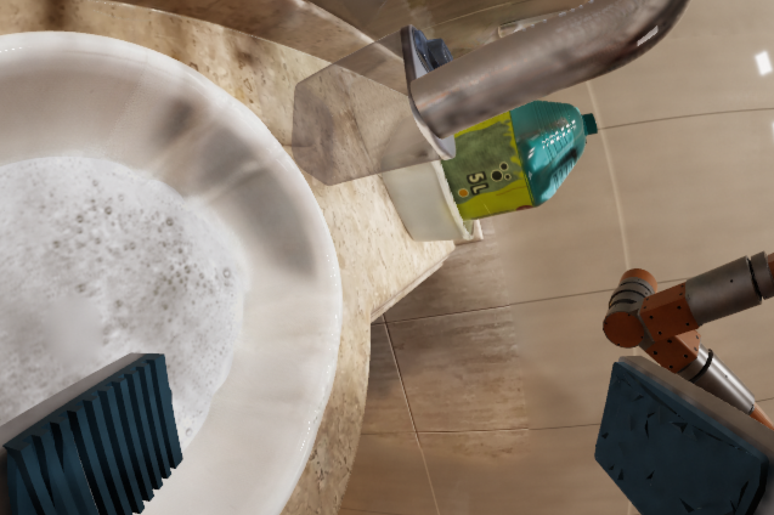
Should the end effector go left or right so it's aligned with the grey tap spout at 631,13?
right
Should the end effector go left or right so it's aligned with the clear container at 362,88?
left
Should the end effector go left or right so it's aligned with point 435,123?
right
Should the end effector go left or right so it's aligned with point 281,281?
left
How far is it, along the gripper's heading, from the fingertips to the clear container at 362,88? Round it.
about 12 inches
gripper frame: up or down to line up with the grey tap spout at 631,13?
up
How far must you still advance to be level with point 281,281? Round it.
about 13 inches
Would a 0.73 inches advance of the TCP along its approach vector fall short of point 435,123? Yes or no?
yes
